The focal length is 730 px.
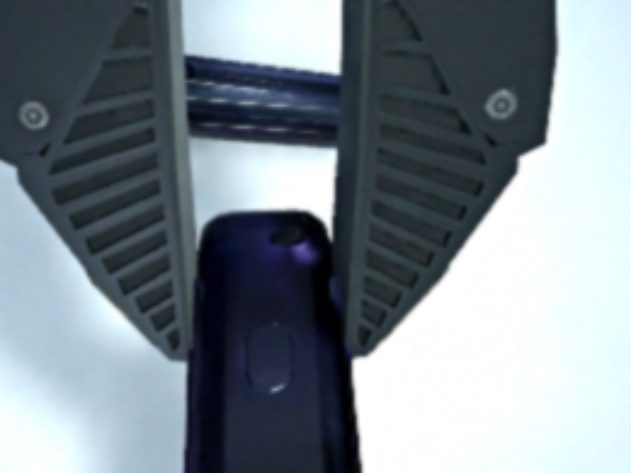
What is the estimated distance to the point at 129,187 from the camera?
4.55 inches

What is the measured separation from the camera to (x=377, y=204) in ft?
0.402

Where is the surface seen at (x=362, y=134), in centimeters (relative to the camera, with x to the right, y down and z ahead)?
(0.7, -1.6, 11.5)

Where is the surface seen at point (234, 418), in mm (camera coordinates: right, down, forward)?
(-14, 31, 125)

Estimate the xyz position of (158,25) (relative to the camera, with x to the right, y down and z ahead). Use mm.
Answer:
(-23, -31, 105)

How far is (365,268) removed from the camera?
0.126 metres

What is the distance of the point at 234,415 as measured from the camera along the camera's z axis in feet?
0.411

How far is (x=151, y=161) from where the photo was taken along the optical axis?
11.5 centimetres

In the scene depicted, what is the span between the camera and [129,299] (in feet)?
0.410

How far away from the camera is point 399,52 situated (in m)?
0.111

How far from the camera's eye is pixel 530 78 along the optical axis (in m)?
0.114

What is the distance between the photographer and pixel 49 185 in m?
0.114
